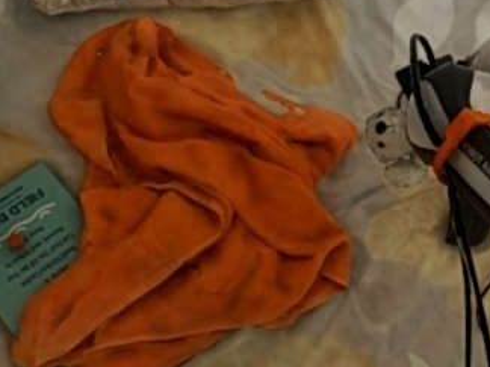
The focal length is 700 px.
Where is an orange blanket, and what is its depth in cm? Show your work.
Location: (226, 257)
Opposite edges: (80, 202), (350, 243)
Apparent span = √((350 - 80)² + (243 - 202)²) = 273 px
Actual span ≈ 37.0 cm
Distance from the camera = focal length · actual span / apparent span = 700 · 37.0 / 273 = 94.9 cm
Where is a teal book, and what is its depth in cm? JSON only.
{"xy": [27, 215], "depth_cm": 94.5}
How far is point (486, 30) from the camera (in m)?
1.26
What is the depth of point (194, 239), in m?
0.94
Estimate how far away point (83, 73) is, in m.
1.06
